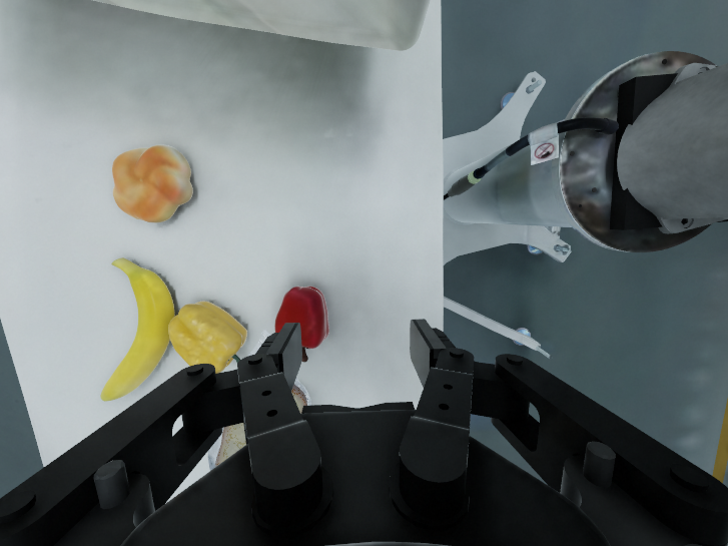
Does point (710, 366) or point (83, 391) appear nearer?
point (83, 391)

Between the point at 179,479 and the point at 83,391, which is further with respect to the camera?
the point at 83,391

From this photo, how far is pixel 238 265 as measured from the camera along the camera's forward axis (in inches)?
15.47

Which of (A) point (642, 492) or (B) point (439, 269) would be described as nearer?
(A) point (642, 492)

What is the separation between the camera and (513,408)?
0.100 metres

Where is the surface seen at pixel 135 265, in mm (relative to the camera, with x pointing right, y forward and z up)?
(-293, 376, 9)

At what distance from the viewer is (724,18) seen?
3.394ft

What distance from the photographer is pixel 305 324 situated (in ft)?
1.142

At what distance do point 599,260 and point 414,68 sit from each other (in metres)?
1.203

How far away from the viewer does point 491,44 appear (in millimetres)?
1029

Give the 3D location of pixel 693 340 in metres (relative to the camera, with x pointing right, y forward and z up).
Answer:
(1.359, 1.245, -0.277)

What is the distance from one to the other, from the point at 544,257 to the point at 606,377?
59.9 centimetres

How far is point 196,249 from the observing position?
1.273ft

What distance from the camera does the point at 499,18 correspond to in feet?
3.331

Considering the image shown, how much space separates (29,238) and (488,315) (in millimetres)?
1263

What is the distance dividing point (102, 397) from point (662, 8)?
1.839m

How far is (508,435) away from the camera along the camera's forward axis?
9.9 cm
